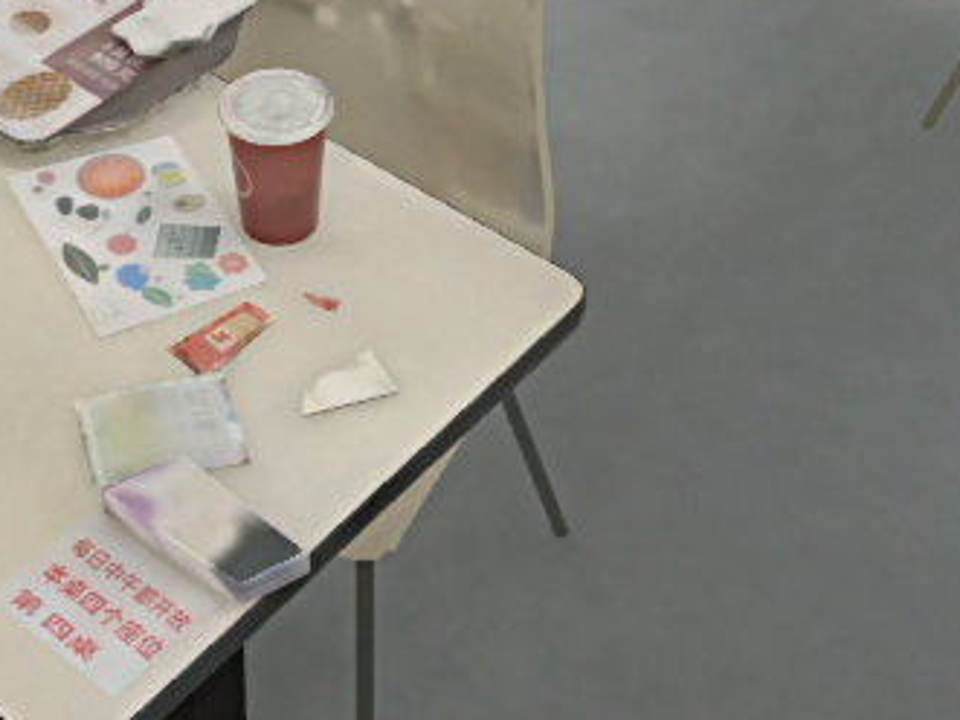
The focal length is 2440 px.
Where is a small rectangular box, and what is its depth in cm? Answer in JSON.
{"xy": [172, 495], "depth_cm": 172.3}
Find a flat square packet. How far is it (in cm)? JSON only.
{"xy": [129, 422], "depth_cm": 180.1}
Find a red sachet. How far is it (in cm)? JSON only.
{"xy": [230, 326], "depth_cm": 188.4}
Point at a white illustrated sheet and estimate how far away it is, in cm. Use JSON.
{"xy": [129, 268], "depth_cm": 194.6}
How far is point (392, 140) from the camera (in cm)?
244.8
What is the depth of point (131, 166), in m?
2.047
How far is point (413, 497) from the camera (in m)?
2.148
